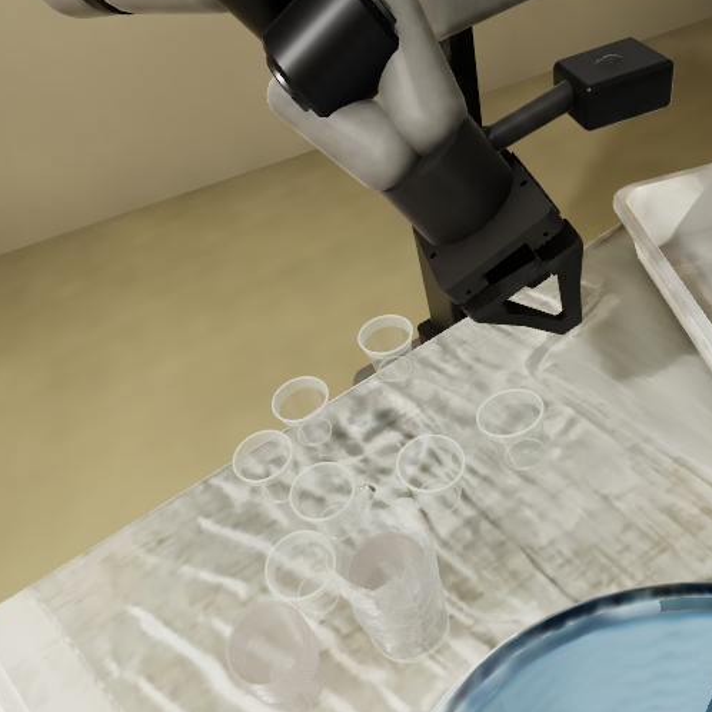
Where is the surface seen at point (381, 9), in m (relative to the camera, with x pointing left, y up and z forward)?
(-0.011, 0.153, 0.279)

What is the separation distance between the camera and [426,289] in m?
1.21

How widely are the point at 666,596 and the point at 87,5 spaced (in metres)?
0.47

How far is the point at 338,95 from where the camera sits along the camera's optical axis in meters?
0.29

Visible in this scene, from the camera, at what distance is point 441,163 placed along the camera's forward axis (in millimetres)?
293

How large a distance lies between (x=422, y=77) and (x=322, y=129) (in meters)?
0.05

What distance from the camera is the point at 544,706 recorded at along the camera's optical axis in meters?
0.26

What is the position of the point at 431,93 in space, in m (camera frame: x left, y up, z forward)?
(-0.034, 0.118, 0.286)

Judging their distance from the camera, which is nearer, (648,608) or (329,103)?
(648,608)

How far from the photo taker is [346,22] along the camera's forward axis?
27.5cm

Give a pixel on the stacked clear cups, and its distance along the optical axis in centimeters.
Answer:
(395, 615), 33.3 centimeters

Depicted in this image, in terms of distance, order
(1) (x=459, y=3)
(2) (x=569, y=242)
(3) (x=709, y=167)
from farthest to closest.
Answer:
(1) (x=459, y=3)
(3) (x=709, y=167)
(2) (x=569, y=242)

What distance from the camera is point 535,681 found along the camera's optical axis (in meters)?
0.24

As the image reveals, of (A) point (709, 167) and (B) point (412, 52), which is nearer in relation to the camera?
(B) point (412, 52)

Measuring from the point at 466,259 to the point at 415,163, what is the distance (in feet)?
0.17

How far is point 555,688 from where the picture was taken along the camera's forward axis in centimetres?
25.6

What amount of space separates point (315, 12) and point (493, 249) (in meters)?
0.13

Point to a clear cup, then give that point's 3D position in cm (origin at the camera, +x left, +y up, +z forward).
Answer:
(393, 332), at (-3.3, 2.1, 55.7)

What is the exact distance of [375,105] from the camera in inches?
11.88
